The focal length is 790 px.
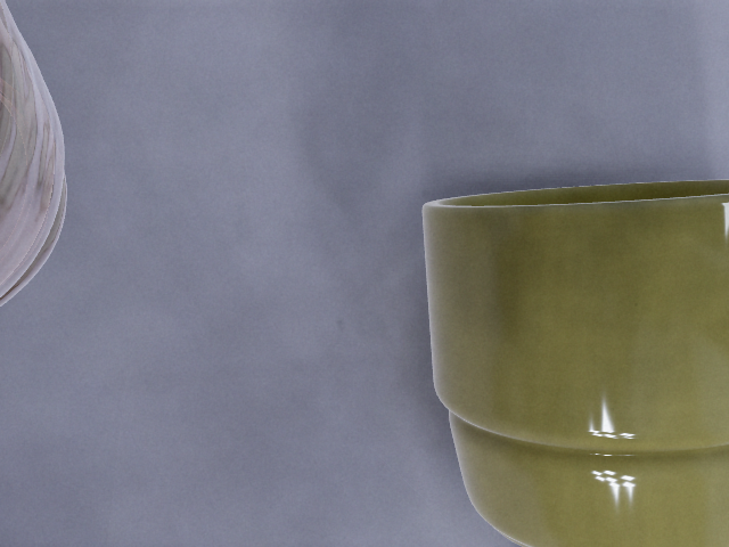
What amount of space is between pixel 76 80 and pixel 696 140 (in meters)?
0.183

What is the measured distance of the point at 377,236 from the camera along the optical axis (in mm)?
220

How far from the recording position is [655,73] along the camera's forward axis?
24.4 cm

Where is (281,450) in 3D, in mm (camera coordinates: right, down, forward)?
(-22, 47, 208)

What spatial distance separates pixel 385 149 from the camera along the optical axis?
0.224m

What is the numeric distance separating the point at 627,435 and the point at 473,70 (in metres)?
0.126

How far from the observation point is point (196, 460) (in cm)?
20.4

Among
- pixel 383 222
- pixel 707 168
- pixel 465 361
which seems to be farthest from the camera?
pixel 707 168

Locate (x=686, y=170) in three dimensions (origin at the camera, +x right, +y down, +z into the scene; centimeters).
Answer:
(9.9, -3.2, 24.3)

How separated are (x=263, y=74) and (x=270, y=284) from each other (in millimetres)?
58

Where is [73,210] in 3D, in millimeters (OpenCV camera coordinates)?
(-75, -16, 204)

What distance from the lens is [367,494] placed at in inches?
8.33

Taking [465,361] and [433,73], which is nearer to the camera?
[465,361]

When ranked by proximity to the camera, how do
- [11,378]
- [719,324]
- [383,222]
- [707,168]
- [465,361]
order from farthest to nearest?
1. [707,168]
2. [383,222]
3. [11,378]
4. [465,361]
5. [719,324]

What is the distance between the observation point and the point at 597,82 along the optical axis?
0.787 ft

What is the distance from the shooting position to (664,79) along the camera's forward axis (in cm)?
24.5

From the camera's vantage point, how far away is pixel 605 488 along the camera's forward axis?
0.151 m

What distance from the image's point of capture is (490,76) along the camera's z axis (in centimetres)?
23.3

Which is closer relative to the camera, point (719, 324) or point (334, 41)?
point (719, 324)

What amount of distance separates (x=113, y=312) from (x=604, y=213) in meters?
0.127

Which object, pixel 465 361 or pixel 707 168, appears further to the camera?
pixel 707 168

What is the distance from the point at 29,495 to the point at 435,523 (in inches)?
4.13
